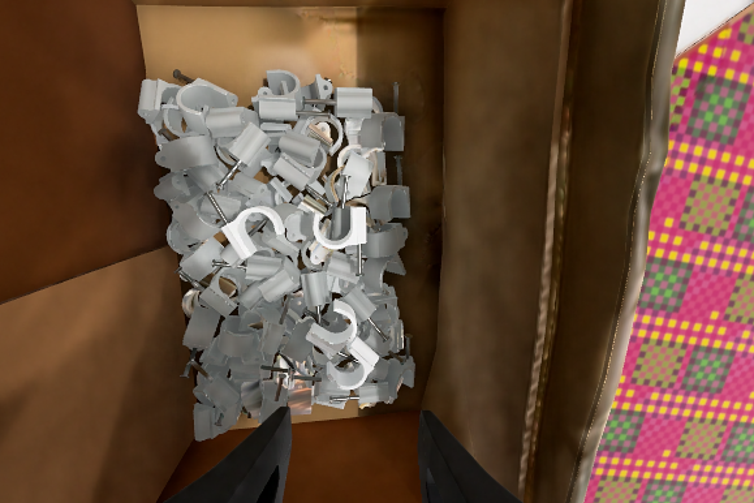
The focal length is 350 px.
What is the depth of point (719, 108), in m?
0.52
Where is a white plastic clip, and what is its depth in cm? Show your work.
Position in the image: (357, 216)
Edge pixels: (318, 241), (365, 241)
Apparent size = 365 - 318 = 47 px
Actual size ~ 2.0 cm
Distance from the camera = focal length * actual size / apparent size = 350 * 2.0 / 47 = 14.9 cm
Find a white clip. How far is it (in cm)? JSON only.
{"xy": [363, 356], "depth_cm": 16.1}
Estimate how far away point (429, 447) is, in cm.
8.7
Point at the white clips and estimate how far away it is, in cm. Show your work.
Position in the image: (248, 340)
Edge pixels: (267, 87), (317, 403)
Apparent size = sqrt((317 - 267)**2 + (403 - 87)**2) = 320 px
Actual size ~ 15.1 cm
Distance from the camera = focal length * actual size / apparent size = 350 * 15.1 / 320 = 16.5 cm
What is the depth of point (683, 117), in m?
0.51
